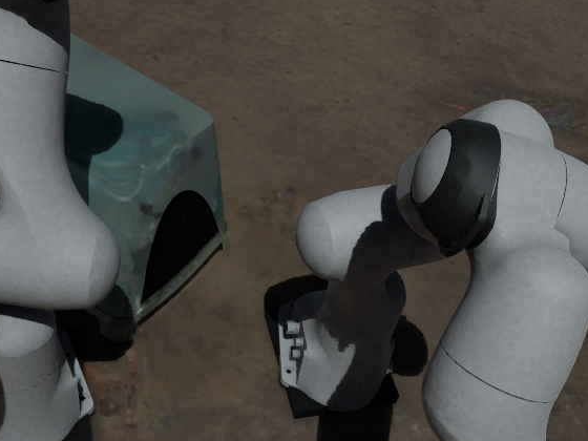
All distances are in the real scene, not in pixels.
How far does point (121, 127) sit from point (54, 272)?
1.192ft

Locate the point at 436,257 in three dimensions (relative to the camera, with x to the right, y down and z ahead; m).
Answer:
(0.183, 0.048, 0.992)

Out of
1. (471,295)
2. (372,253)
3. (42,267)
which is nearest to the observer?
(471,295)

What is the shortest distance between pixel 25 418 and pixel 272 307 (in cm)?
43.1

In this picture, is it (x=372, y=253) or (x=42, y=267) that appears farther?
(x=372, y=253)

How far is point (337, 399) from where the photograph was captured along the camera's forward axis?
117.5 cm

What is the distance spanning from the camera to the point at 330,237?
926 millimetres

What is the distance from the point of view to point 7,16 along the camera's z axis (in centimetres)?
79.2

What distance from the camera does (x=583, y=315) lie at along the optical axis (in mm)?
592

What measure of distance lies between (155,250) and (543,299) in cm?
74.1

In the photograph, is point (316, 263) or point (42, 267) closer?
point (42, 267)

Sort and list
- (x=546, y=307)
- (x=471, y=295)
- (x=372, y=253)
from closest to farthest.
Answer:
(x=546, y=307), (x=471, y=295), (x=372, y=253)

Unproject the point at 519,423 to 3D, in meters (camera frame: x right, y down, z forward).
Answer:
(0.181, 0.163, 0.604)

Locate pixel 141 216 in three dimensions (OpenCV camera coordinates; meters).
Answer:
(-0.207, -0.002, 1.130)

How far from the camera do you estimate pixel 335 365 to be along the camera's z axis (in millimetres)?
1137

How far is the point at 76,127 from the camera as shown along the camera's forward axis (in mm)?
1127

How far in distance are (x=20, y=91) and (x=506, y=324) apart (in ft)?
1.693

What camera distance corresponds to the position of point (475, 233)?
0.625 metres

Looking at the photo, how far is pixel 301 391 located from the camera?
1.197 meters

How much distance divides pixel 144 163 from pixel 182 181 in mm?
96

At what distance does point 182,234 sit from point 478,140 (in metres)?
0.708

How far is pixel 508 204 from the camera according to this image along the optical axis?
2.060ft

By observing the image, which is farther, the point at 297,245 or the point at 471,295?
the point at 297,245
